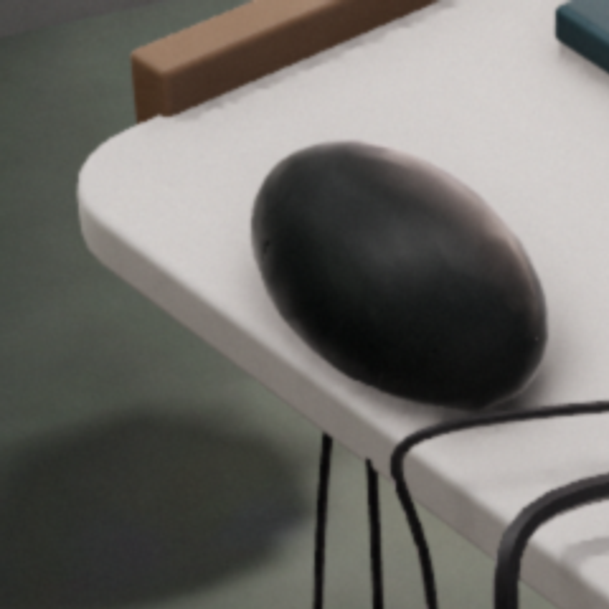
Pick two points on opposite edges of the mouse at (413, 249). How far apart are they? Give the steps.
Actual size ≈ 5.6 cm
Edges: (349, 377), (451, 174)
Size in pixels = √((451 - 349)² + (377 - 174)²) = 227 px
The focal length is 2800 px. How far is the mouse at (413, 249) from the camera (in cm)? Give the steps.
Distance = focal length · actual size / size in pixels = 2800 · 5.6 / 227 = 69.1 cm
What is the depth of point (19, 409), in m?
1.697
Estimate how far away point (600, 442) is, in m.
0.641
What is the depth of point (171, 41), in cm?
74.7
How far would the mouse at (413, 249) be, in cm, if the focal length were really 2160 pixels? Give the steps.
Distance = focal length · actual size / size in pixels = 2160 · 5.6 / 227 = 53.3 cm
